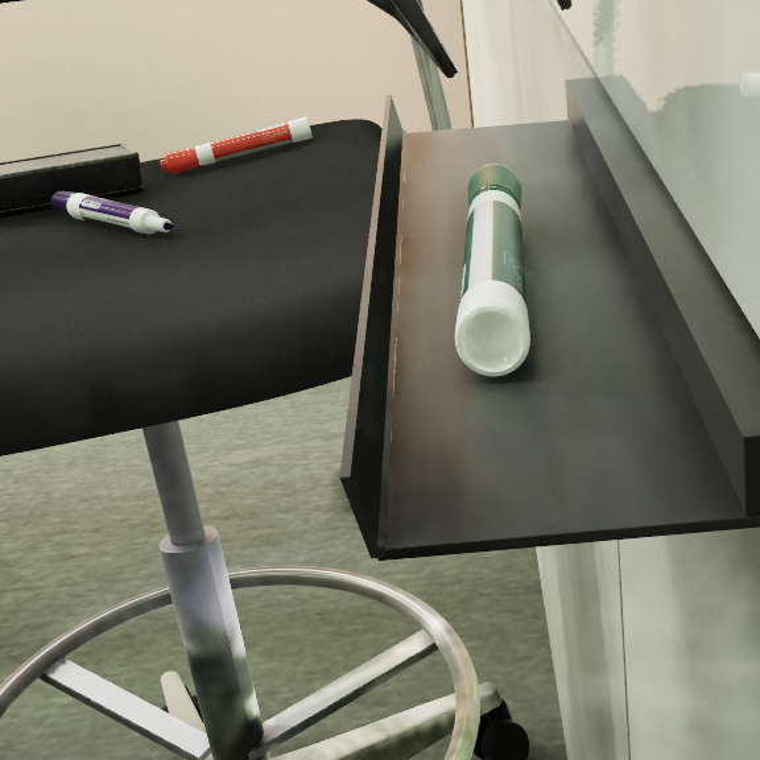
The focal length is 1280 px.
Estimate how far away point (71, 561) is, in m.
1.932
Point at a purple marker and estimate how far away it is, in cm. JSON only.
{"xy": [131, 218], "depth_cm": 85.0}
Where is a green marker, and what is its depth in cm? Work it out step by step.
Location: (499, 263)
Edge pixels: (461, 283), (524, 283)
Size in the image = 524 - 461 = 63 px
Actual size ≈ 1.5 cm
Depth = focal length · actual size / size in the image = 1280 · 1.5 / 63 = 30.5 cm
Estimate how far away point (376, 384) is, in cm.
27.6
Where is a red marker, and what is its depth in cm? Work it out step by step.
Location: (250, 145)
Edge pixels: (196, 155), (310, 127)
Size in the image = √((310 - 196)² + (155 - 127)²) = 117 px
Actual size ≈ 9.2 cm
Depth = focal length · actual size / size in the image = 1280 · 9.2 / 117 = 100.6 cm
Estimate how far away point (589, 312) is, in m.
0.323
